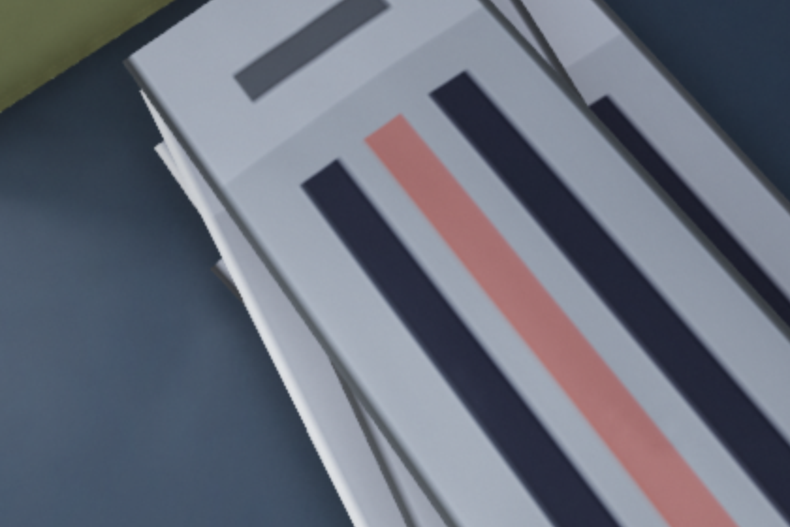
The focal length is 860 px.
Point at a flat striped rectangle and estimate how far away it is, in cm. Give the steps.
Pixel: (553, 403)
Edges: (443, 521), (727, 261)
Size in pixels = √((727 - 443)² + (521 - 261)²) = 385 px
True size ≈ 6.4 cm
Depth = focal length · true size / size in pixels = 860 · 6.4 / 385 = 14.3 cm
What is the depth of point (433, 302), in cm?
14.6
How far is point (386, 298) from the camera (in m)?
0.147
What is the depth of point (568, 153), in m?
0.150
